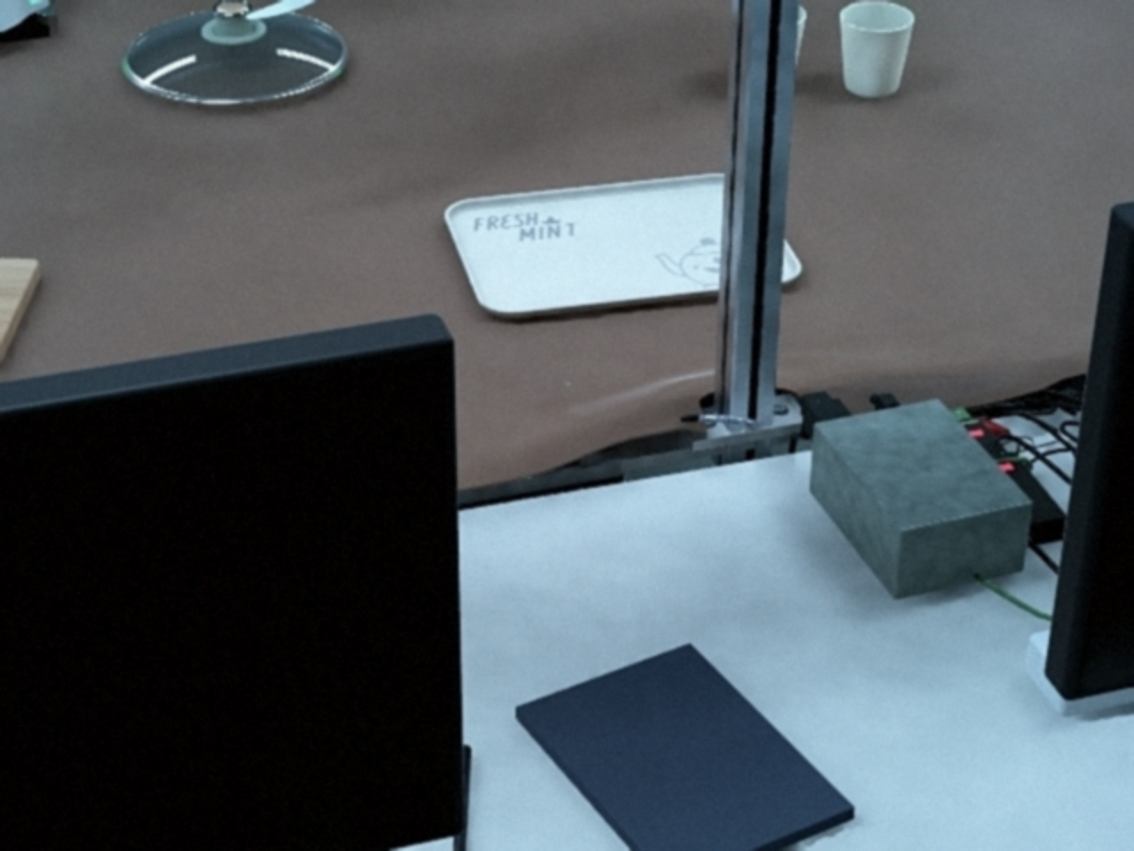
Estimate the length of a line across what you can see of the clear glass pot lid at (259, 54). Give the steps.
Real size ≈ 24.2 cm
Endpoints: (124, 54), (349, 54)
Apparent size = 349 − 124 = 225 px
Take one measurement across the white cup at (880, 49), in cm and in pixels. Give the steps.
Real size ≈ 6.8 cm
Endpoints: (842, 49), (906, 49)
Apparent size = 906 − 842 = 64 px
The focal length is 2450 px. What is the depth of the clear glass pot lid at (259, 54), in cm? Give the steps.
Distance = focal length × real size / apparent size = 2450 × 24.2 / 225 = 263.5 cm
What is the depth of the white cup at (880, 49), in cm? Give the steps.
Distance = focal length × real size / apparent size = 2450 × 6.8 / 64 = 260.3 cm
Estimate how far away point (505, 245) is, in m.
2.31
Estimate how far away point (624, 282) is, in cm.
225.7
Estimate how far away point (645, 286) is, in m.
2.25
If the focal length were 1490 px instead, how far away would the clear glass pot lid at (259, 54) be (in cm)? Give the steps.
Distance = focal length × real size / apparent size = 1490 × 24.2 / 225 = 160.3 cm
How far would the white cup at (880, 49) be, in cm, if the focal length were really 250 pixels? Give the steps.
Distance = focal length × real size / apparent size = 250 × 6.8 / 64 = 26.6 cm
